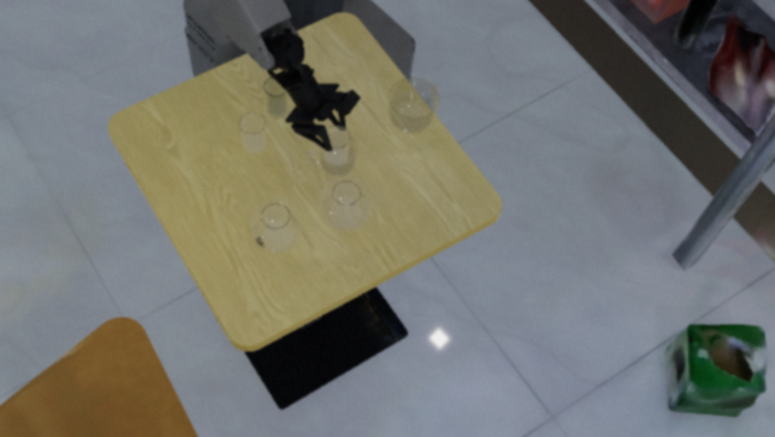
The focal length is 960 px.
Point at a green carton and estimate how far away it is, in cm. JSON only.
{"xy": [718, 365], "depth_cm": 241.2}
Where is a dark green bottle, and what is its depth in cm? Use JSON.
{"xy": [698, 0], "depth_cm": 222.4}
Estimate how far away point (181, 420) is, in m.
2.017
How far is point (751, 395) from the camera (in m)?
2.332
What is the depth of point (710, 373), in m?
2.341
